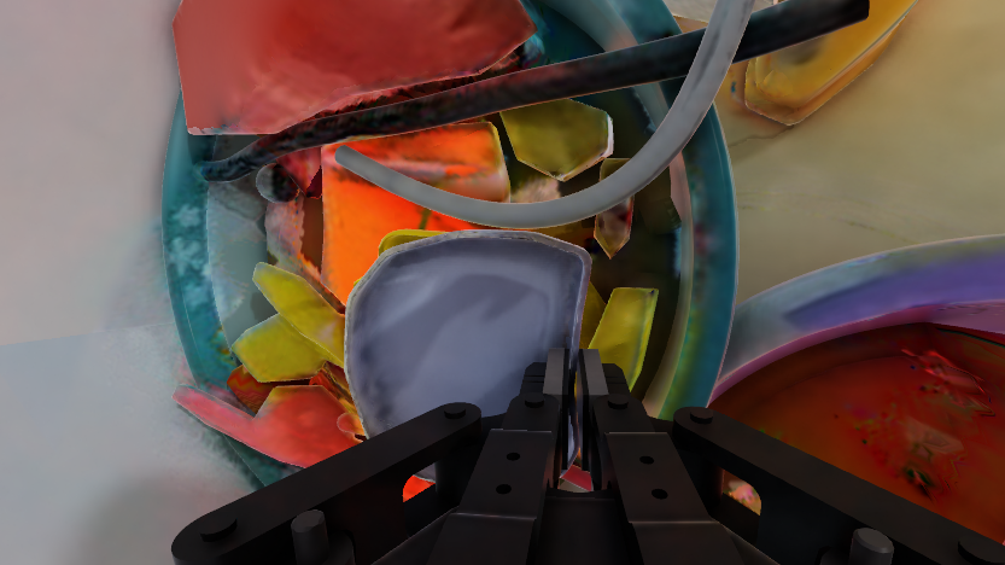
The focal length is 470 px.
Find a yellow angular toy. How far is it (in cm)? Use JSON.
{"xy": [287, 350], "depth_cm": 29.7}
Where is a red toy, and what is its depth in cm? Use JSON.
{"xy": [311, 434], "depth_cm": 30.1}
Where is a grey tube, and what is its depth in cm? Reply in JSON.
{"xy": [571, 210], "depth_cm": 18.5}
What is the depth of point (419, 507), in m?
0.106
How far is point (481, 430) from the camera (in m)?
0.109
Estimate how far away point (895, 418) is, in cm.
17.9
